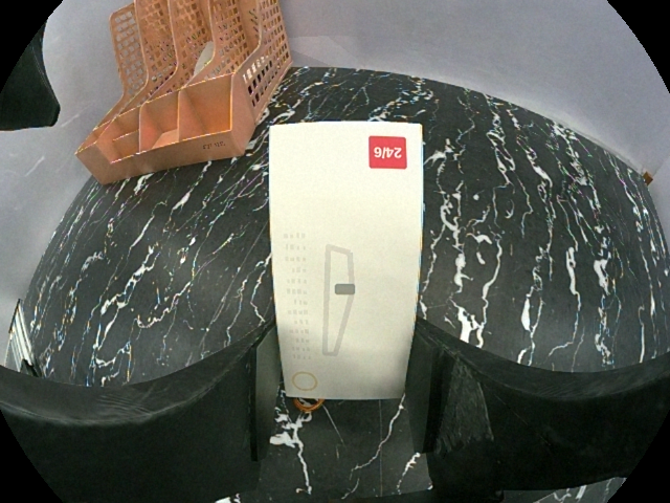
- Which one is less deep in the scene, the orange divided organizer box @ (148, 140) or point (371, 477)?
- point (371, 477)
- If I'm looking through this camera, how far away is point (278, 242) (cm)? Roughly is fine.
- around 9 centimeters
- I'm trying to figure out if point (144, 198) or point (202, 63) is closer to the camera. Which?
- point (144, 198)
